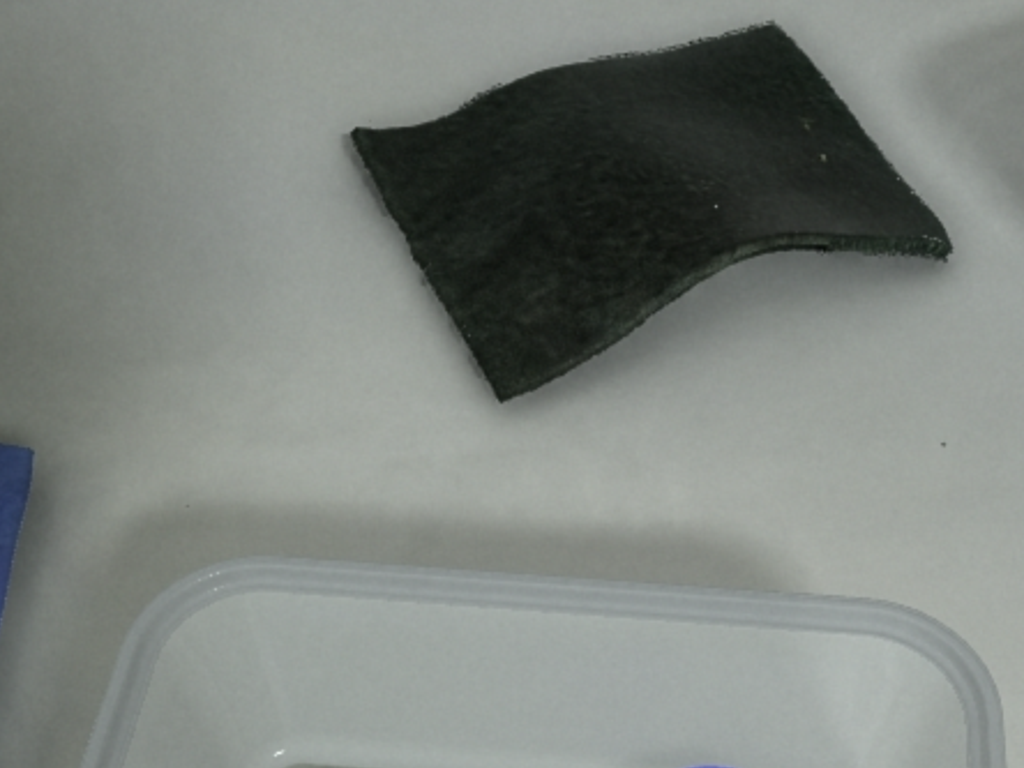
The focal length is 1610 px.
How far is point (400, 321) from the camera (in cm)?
45.2
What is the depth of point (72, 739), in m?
0.37
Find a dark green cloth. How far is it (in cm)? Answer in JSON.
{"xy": [746, 167], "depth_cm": 46.5}
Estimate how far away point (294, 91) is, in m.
0.52
